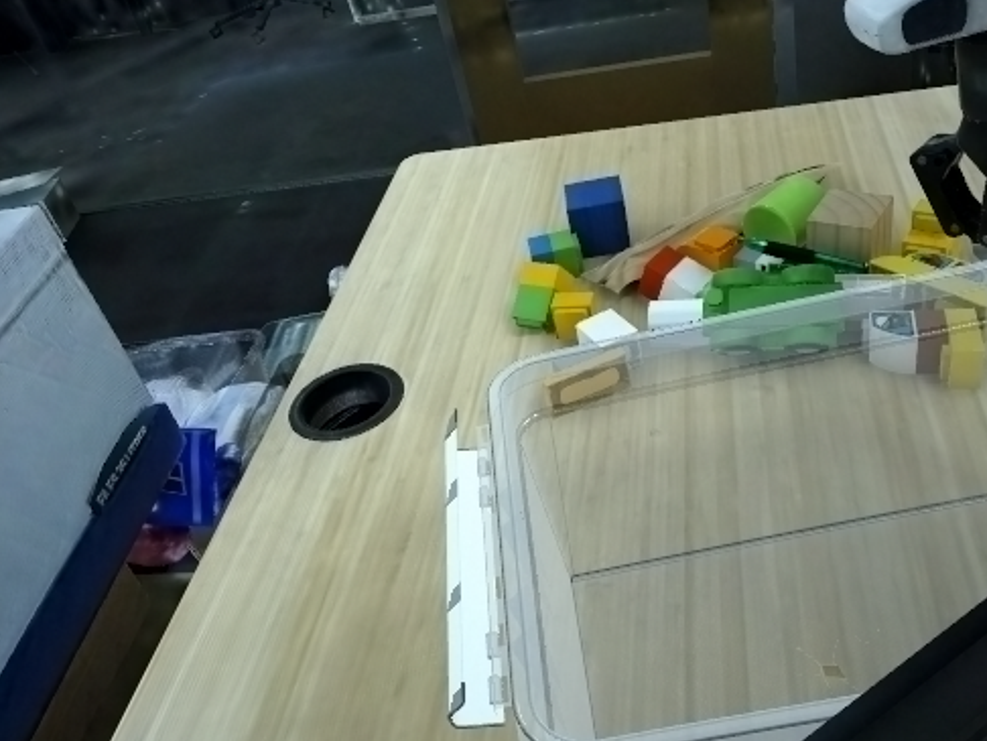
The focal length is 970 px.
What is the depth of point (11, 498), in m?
0.83
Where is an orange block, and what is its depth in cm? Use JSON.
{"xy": [705, 250], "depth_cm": 76.7}
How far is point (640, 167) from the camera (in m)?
0.99
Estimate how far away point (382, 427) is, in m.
0.73
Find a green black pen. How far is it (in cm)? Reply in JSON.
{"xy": [776, 250], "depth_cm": 73.2}
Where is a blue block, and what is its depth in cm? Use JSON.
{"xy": [606, 216], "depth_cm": 84.2}
